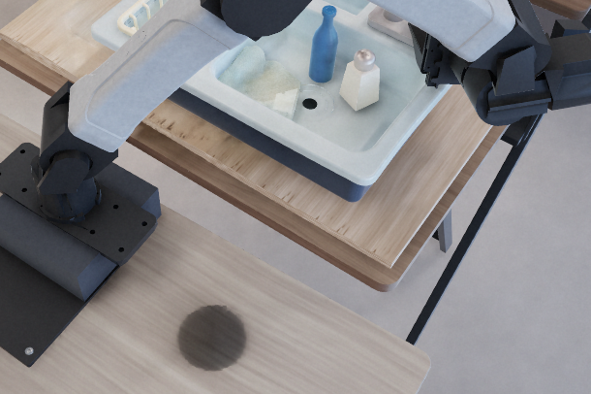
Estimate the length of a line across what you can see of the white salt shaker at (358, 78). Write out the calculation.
Actual span ~ 4.4 cm
Edge pixels: (343, 78), (379, 80)
Apparent span = sqrt((379 - 343)**2 + (80 - 78)**2) = 36 px
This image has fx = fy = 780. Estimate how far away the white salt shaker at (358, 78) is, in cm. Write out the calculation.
Distance = focal length * actual span / apparent span = 780 * 4.4 / 36 = 95.3 cm
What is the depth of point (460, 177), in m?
0.945
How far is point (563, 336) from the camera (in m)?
1.565
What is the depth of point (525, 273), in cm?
165.1
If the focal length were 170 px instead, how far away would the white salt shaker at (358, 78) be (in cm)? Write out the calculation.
Distance = focal length * actual span / apparent span = 170 * 4.4 / 36 = 20.8 cm
